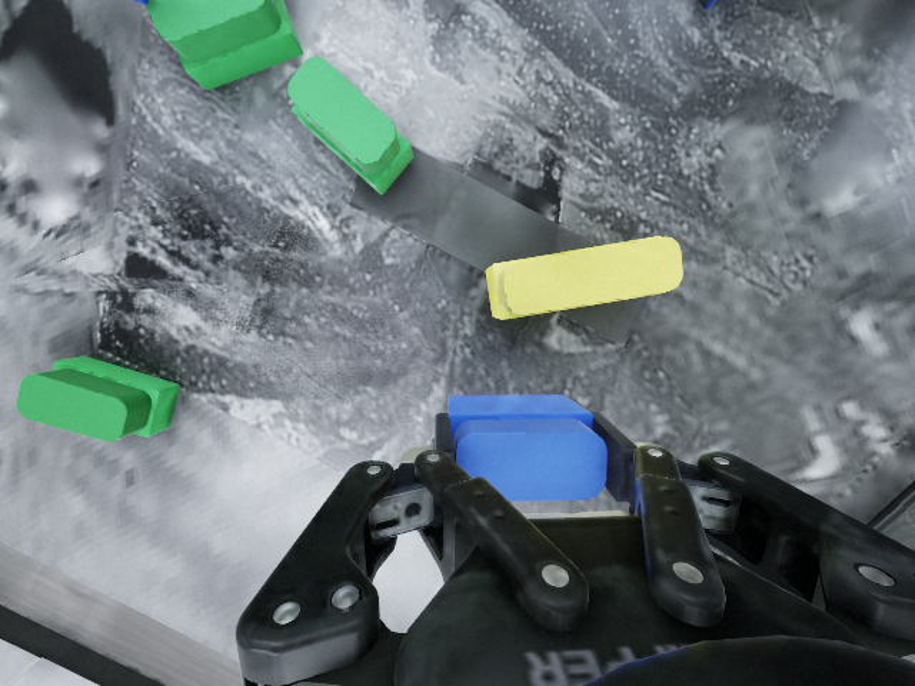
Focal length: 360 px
Quick check: the yellow block at pixel x=518, y=287 wider than 0.7in? True or false?
True.
Please report the distance between the lens and the green block at pixel x=80, y=393.
8.0in.
How much does the yellow block at pixel x=518, y=287 measure along its longest side?
3.9in.
